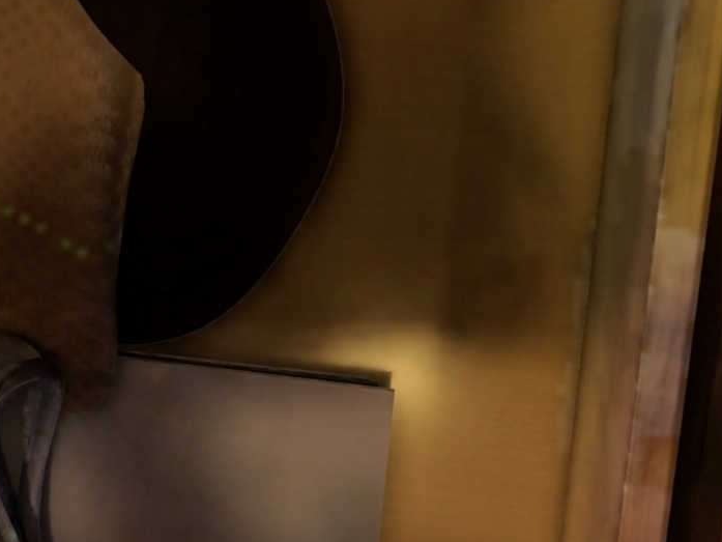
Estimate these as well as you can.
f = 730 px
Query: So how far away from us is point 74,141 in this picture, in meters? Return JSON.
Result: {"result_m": 0.306}
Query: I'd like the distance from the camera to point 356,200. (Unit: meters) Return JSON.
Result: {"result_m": 0.337}
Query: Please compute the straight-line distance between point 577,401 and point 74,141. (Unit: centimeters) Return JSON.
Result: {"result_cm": 25.6}
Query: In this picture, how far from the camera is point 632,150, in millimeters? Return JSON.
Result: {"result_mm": 301}
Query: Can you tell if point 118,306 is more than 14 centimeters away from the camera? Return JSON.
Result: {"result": true}
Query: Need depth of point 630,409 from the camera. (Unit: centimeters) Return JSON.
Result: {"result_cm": 28.5}
